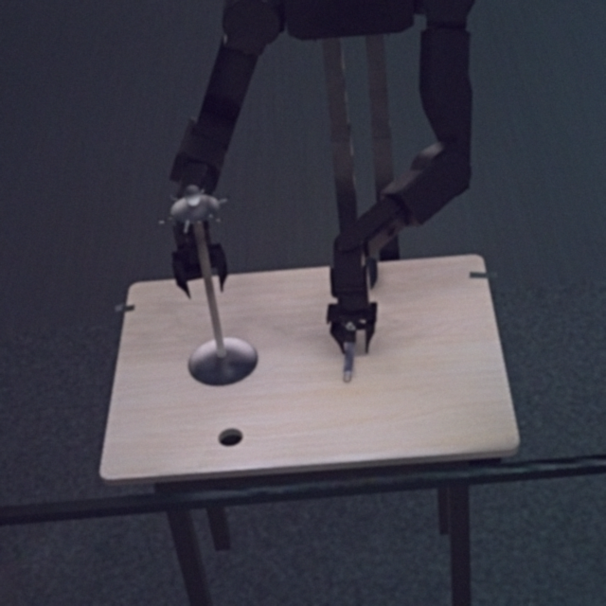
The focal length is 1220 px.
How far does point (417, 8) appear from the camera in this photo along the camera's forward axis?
8.050 ft

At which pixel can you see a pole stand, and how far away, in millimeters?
(213, 357), 2524 millimeters

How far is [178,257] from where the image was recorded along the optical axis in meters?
2.465

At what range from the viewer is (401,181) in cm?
247.2

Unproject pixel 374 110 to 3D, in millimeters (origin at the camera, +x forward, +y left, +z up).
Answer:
(2752, -161, 435)

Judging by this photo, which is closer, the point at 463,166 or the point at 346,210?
the point at 463,166

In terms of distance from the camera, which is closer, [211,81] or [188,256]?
[188,256]

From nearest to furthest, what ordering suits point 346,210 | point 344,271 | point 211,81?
point 344,271 < point 211,81 < point 346,210

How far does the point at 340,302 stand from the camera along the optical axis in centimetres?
243.7

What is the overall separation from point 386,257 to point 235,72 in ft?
2.210

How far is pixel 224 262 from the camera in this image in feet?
8.094

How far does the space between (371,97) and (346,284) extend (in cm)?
53.9

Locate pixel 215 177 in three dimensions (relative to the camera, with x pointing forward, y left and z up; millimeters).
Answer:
(2673, 192, 275)

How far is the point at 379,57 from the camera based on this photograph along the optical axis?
2667 mm

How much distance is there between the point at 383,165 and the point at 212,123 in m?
0.413

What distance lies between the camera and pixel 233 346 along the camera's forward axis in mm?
2548

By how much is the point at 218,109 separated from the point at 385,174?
434 mm

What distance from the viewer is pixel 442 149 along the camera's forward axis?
2471 mm
